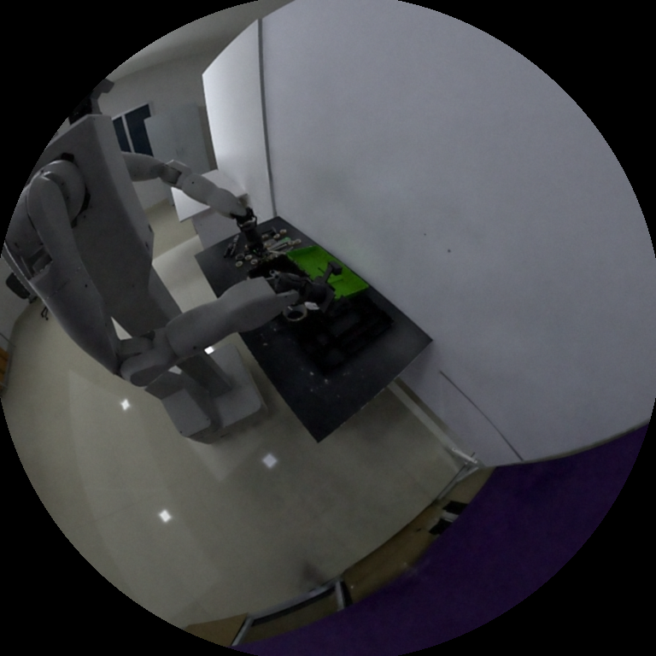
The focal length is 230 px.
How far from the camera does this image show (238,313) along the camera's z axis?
0.493m

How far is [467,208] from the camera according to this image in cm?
49.1

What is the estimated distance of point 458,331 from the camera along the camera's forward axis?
761 millimetres

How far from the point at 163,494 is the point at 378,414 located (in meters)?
1.619

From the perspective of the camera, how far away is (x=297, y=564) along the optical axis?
850 millimetres

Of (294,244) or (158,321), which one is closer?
(158,321)

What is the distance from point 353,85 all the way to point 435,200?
1.603ft

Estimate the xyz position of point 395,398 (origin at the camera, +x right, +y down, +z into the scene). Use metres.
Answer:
(0.457, 0.480, 1.479)

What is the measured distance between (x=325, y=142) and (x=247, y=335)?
33.32 inches

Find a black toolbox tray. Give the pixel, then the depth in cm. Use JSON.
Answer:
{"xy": [342, 335], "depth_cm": 87.0}

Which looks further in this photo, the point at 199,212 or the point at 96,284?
the point at 199,212

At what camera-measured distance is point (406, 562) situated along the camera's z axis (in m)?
0.642

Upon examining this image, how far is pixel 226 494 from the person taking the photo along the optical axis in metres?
1.082

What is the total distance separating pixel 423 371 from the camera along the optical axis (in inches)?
41.93

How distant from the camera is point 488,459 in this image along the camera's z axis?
0.921 meters

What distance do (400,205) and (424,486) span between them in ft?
5.033

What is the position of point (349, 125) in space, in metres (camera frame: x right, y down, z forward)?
(0.076, -0.709, 0.586)
